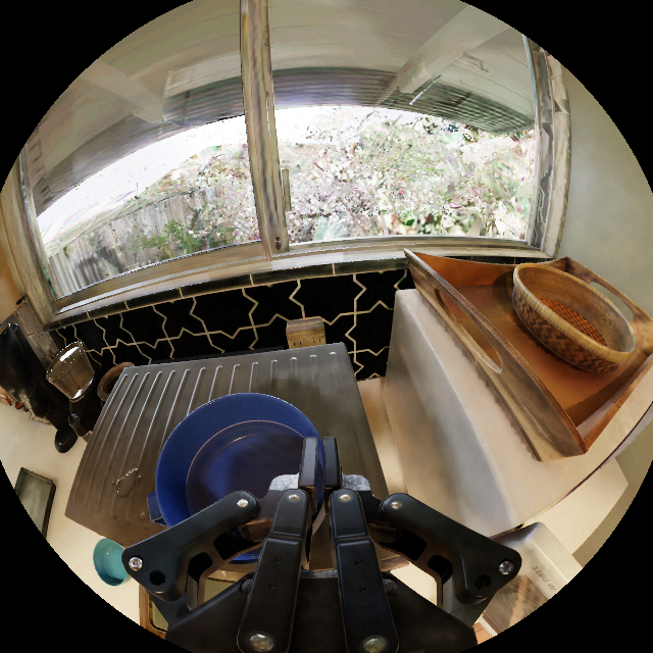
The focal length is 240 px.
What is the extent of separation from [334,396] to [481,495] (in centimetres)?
20.2

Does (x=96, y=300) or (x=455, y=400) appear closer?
(x=455, y=400)

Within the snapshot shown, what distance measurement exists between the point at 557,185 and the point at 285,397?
2.966 ft

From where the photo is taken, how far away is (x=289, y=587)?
0.118ft

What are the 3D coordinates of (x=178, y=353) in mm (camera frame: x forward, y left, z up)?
(505, 355, -65)

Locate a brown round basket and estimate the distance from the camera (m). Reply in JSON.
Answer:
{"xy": [558, 305], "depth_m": 0.306}

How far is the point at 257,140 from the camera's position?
0.341 meters

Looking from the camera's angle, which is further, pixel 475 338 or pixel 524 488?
pixel 475 338

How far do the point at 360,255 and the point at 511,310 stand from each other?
0.992 feet

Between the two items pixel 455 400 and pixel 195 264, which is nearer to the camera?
pixel 455 400

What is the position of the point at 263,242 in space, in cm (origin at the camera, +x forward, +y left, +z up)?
(44.1, 12.2, 16.3)

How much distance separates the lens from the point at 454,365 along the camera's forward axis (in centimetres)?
24.6

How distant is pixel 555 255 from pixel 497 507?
768mm

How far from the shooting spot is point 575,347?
6.99 inches

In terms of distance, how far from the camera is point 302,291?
0.462m

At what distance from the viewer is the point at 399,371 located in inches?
16.27

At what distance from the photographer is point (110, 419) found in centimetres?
24.6

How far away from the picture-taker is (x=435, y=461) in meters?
0.260
